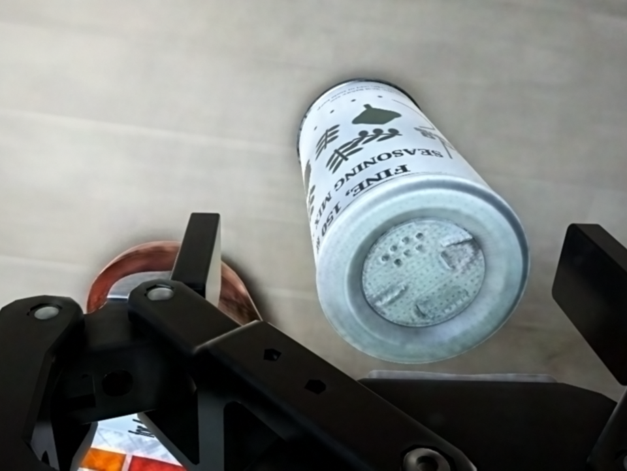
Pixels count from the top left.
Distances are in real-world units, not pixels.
pixel 0,34 / pixel 567,462 distance: 22.6cm
measured depth of pixel 0,34: 22.1cm
the white shaker can at 431,235 depth value: 14.5cm
